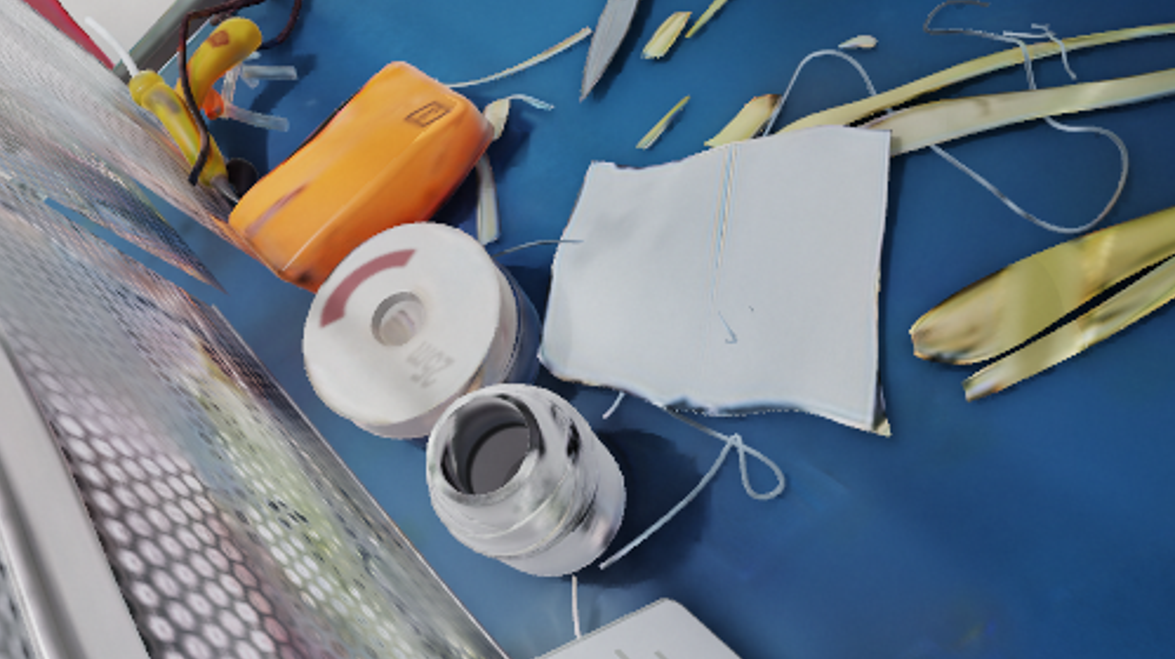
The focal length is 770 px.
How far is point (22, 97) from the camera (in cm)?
36.7
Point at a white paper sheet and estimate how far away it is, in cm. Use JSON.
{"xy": [646, 269], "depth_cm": 41.7}
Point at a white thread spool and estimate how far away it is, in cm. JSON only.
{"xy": [556, 504], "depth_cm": 31.6}
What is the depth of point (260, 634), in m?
0.223
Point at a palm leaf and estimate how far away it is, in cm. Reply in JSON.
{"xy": [1112, 250], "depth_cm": 32.8}
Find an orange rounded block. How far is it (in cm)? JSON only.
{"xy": [297, 215], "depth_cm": 47.2}
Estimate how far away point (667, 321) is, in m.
0.402
